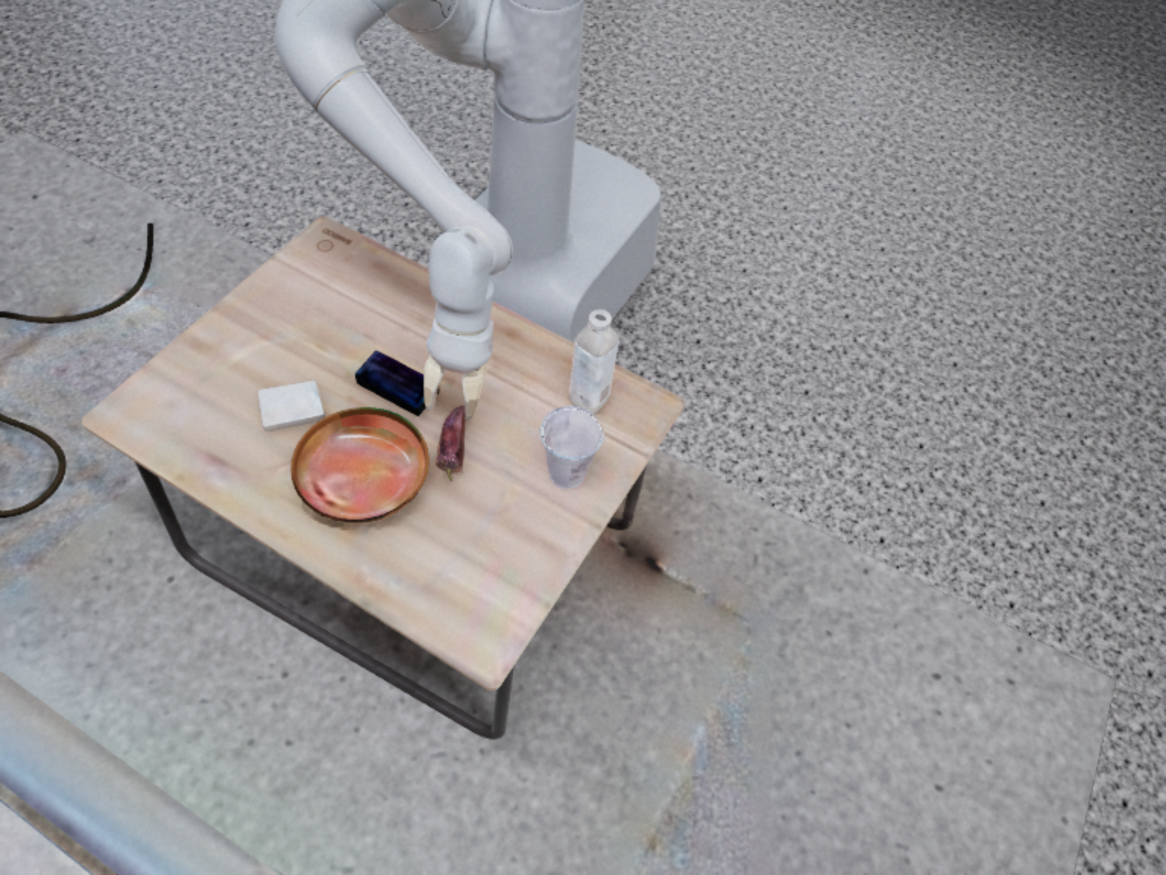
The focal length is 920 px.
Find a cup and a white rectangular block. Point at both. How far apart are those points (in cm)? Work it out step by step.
Cup: at (573, 430), depth: about 145.0 cm
White rectangular block: at (296, 407), depth: about 149.7 cm
Difference in the image plane: about 45.3 cm
Depth difference = 149.7 - 145.0 = 4.7 cm
Distance = sqrt(difference in the image plane^2 + depth difference^2) = sqrt(45.3^2 + 4.7^2) = 45.5 cm
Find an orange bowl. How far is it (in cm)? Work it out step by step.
Position in the image: (377, 456)
Edges: (314, 511), (405, 419)
Span in pixels = sqrt((405 - 314)^2 + (511 - 419)^2) = 129 px
Real span: about 20.4 cm
Depth = focal length * real span / span in pixels = 920 * 20.4 / 129 = 145.5 cm
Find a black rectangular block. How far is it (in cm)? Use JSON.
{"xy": [390, 379], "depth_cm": 153.5}
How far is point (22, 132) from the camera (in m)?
2.494
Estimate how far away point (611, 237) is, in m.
2.050
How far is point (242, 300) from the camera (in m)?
1.638
